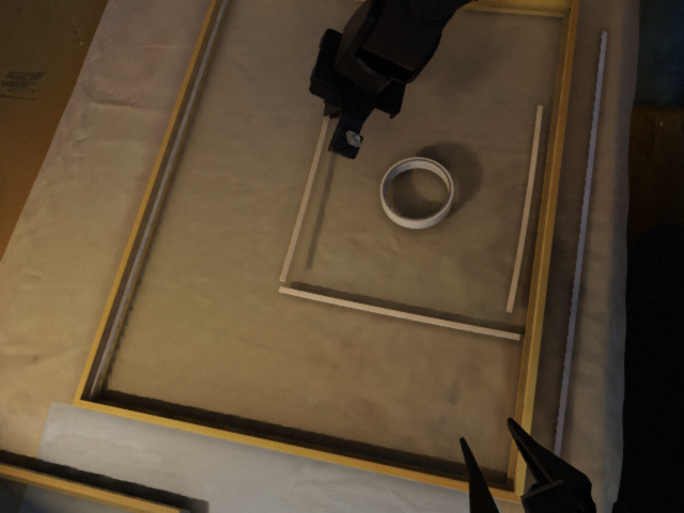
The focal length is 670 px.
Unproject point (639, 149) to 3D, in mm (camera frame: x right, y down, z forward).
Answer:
(743, -268, 1677)

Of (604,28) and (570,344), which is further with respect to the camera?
(604,28)

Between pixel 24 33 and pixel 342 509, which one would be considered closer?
pixel 342 509

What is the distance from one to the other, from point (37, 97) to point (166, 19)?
0.20 m

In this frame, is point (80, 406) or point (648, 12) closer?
point (80, 406)

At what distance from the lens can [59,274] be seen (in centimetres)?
79.6

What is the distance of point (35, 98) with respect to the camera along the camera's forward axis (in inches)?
35.35

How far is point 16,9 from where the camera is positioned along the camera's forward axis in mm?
962

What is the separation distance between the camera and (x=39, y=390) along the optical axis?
0.75 metres

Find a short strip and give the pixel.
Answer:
(526, 213)

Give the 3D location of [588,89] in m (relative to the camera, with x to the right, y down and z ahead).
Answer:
(0.292, -0.198, 0.797)

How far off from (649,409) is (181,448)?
2.962 feet

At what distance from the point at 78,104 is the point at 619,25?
27.34 inches

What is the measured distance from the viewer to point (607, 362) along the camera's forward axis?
0.68 m

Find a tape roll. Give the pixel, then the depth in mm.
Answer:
(445, 211), 736 mm

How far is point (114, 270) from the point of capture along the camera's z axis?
2.585 feet

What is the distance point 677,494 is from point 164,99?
3.498 ft

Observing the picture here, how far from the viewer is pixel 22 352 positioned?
76.5 cm

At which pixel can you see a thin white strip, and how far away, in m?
(562, 399), 0.668 m

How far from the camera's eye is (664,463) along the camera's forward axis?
1.19m
